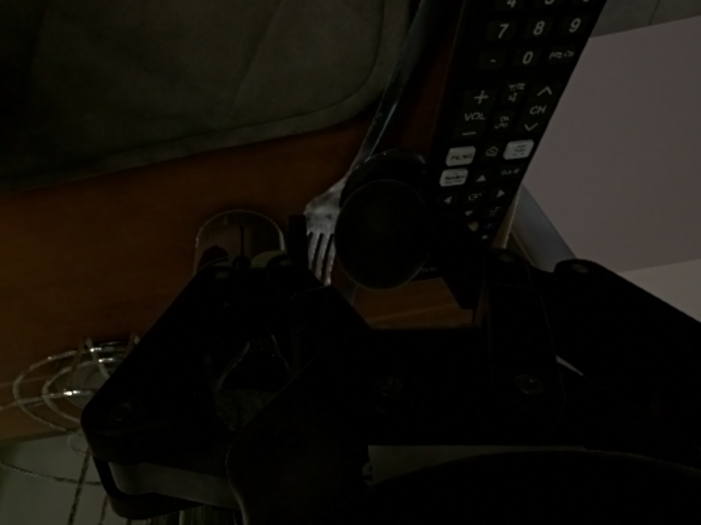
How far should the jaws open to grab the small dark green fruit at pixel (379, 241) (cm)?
Something like 3.9 centimeters.
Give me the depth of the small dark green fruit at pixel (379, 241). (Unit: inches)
About 6.1 inches.
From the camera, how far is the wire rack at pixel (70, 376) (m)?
Looks like 0.216 meters.
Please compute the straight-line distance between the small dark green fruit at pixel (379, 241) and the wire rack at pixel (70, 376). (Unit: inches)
About 6.9 inches.
